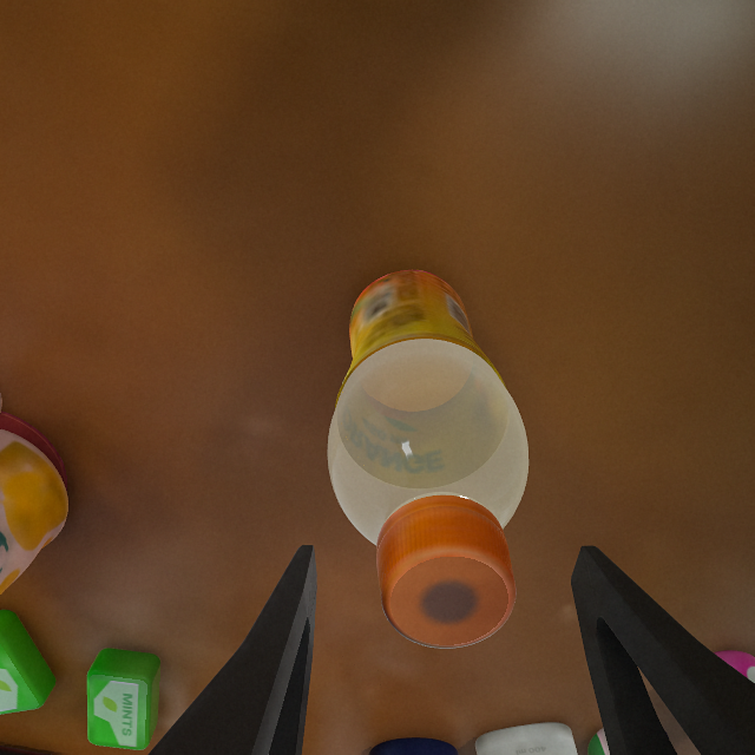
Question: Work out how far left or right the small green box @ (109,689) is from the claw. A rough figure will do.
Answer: 9 inches left

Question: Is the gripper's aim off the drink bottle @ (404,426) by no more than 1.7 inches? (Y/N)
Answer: Y

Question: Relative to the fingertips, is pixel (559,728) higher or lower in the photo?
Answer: Lower

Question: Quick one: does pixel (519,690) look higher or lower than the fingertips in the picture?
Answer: Lower

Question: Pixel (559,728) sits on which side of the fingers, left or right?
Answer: Right

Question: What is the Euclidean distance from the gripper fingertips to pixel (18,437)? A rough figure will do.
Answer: 12 inches

